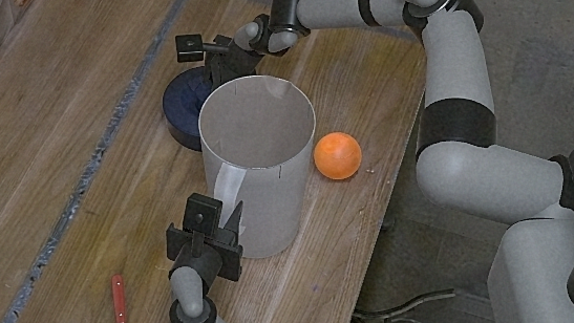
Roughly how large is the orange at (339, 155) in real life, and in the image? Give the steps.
Real span ≈ 7.7 cm
Edges: (314, 155), (362, 155)
Span in pixels = 362 - 314 = 48 px
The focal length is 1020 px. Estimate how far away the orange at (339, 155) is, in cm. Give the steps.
Distance from the camera = focal length × real span / span in pixels = 1020 × 7.7 / 48 = 163.6 cm
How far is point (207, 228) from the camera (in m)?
1.249
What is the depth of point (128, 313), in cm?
149.1
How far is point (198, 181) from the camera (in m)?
1.644
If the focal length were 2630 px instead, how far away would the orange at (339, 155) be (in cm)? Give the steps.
Distance from the camera = focal length × real span / span in pixels = 2630 × 7.7 / 48 = 421.9 cm
